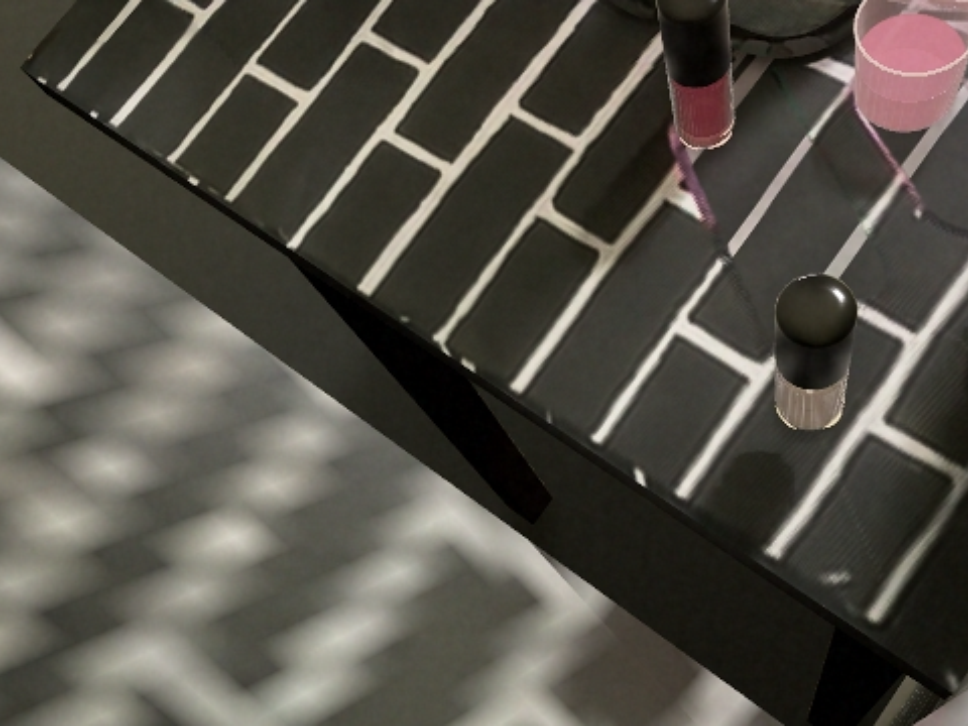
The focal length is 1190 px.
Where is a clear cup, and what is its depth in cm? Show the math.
Position in the image: (916, 81)
Edge pixels: (855, 65), (965, 65)
Size in pixels = 965 - 855 = 110 px
True size ~ 4.0 cm
Depth = focal length * true size / size in pixels = 1190 * 4.0 / 110 = 43.3 cm
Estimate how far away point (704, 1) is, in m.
0.415
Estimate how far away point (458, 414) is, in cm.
89.4
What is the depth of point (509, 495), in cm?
108.9
